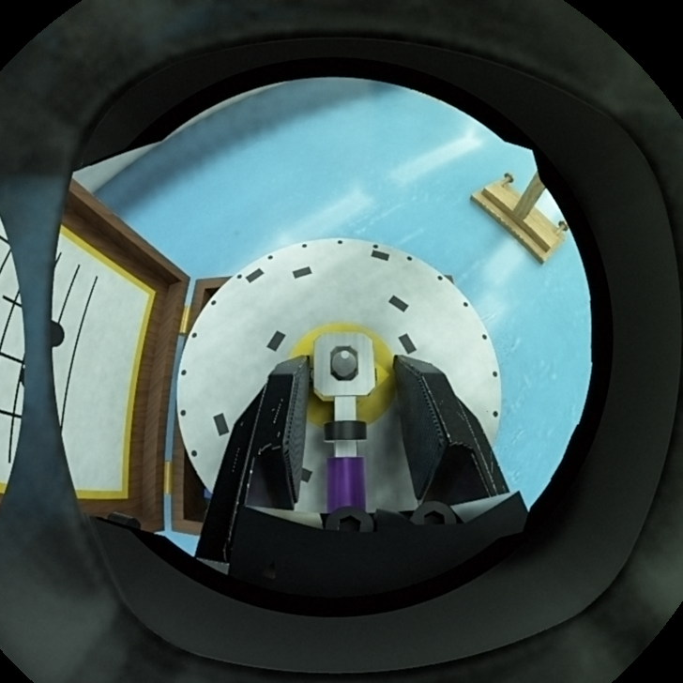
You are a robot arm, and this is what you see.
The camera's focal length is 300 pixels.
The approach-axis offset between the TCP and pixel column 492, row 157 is 302 mm.
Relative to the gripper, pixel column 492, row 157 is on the right.
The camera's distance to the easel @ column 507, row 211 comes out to 233 mm.
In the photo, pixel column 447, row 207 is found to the right of the gripper.
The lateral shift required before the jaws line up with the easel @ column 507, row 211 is 168 mm right.
